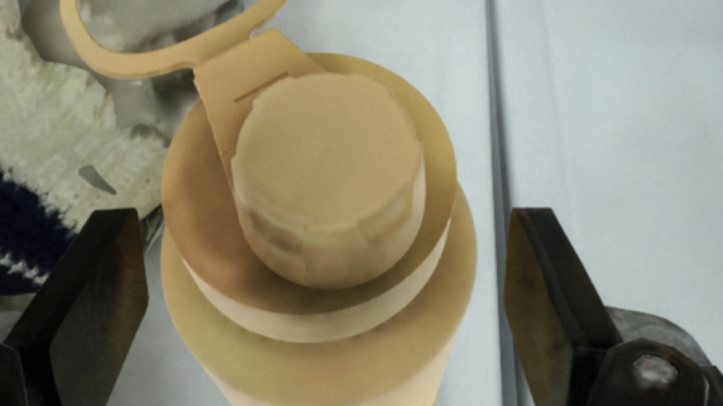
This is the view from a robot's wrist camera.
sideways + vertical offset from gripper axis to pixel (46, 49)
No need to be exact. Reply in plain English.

To center pixel (46, 49) on the tool axis, the gripper moves 18 cm to the left and 5 cm down.

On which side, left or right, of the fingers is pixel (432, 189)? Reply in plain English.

With the gripper as reference, pixel (432, 189) sits to the right.

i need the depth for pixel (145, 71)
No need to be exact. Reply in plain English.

From the lens, pixel (145, 71) is about 19 cm away.

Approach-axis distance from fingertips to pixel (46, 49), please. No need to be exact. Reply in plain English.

The gripper's remaining advance to be level with pixel (46, 49) is 28 cm.

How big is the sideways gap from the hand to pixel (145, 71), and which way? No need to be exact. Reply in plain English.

Taken left-right from the claw, pixel (145, 71) is located 5 cm to the left.

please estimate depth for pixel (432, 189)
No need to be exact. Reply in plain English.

Along the camera's viewing axis, pixel (432, 189) is 16 cm out.

